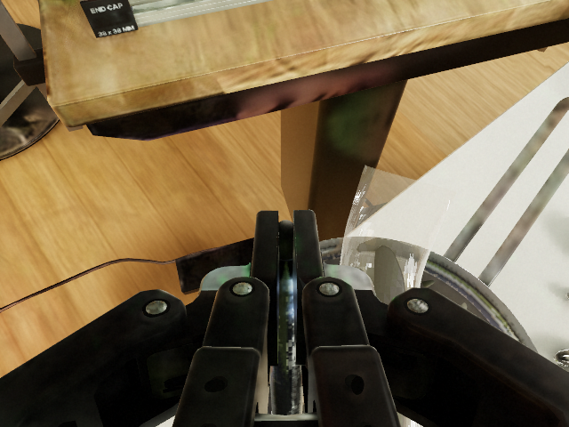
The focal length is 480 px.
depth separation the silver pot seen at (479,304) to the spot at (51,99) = 15 centimeters
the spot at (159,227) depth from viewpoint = 114 centimeters
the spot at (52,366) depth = 9 centimeters
